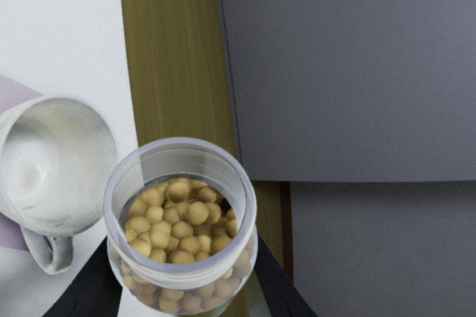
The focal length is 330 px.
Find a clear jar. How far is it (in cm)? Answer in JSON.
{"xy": [211, 282], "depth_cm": 7.9}
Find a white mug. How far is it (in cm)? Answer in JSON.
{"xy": [20, 165], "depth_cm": 21.2}
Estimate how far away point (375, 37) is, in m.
1.28
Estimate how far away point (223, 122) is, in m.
1.75
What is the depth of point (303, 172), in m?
1.59
